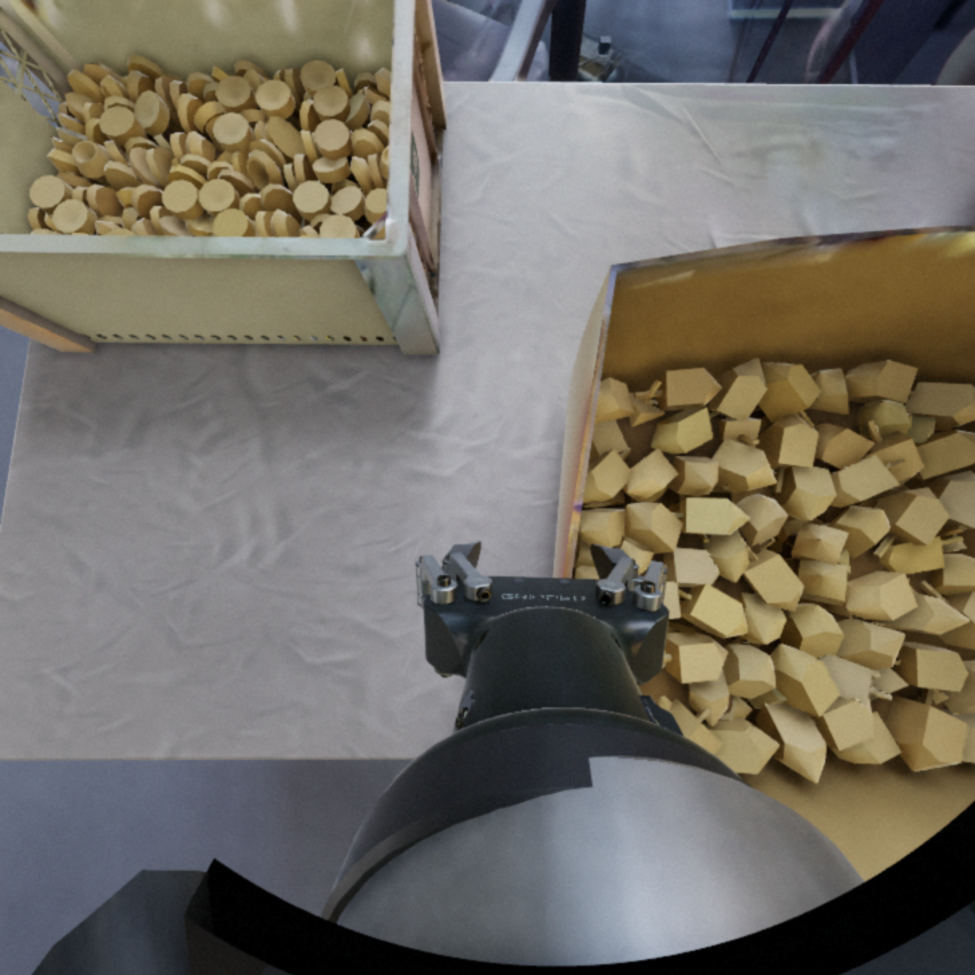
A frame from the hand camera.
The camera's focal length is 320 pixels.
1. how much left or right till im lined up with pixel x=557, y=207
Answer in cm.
2.8 right
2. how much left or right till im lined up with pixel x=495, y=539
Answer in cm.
4.1 left
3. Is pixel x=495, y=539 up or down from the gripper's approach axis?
down
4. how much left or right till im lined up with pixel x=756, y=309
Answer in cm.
16.1 right
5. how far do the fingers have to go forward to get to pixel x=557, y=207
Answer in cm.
23.7
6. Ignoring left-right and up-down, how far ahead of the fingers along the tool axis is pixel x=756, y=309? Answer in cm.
4.1
